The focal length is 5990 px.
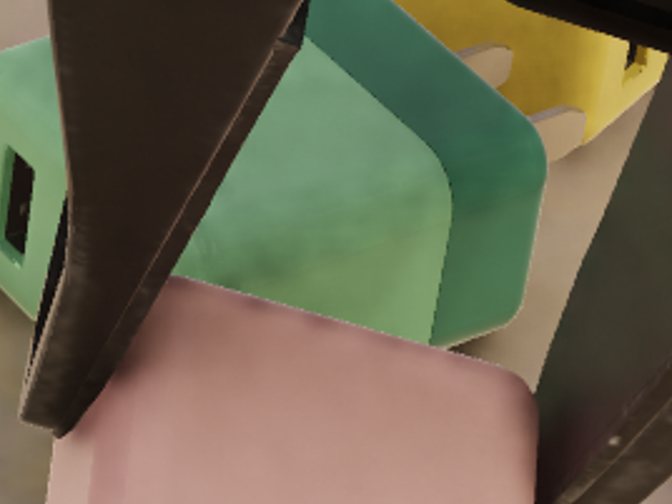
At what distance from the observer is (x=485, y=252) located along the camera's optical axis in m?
0.607

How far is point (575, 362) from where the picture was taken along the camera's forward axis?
55.2 cm

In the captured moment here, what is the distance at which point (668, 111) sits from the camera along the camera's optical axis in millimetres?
548

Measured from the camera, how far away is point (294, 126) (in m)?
0.600

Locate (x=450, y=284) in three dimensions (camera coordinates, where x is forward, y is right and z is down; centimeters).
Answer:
(60.6, 1.2, 0.3)

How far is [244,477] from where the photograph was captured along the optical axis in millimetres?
532

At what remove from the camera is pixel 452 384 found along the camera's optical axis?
0.547 m

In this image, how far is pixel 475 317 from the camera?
0.612m

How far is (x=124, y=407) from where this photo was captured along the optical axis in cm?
53.5

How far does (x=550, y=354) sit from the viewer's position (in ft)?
1.837
